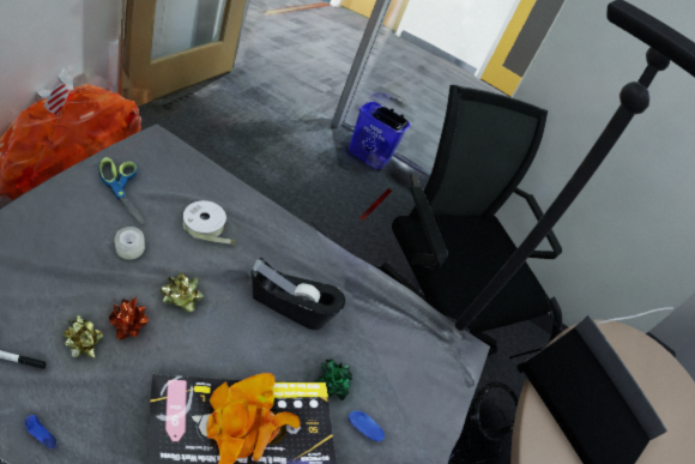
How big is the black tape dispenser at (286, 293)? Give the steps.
Actual size: about 14.7 cm
Opposite edges: (251, 280), (337, 313)
Size in pixels = sqrt((337 - 251)^2 + (313 - 280)^2) = 92 px
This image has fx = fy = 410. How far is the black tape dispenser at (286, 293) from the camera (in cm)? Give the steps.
Depth = focal length * actual size / size in pixels = 410 * 14.7 / 92 = 65.5 cm
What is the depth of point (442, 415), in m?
0.63
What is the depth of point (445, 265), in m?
1.28
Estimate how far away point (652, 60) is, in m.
0.37
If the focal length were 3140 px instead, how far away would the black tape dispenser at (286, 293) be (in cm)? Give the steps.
Depth = focal length * actual size / size in pixels = 3140 * 14.7 / 92 = 501.7 cm
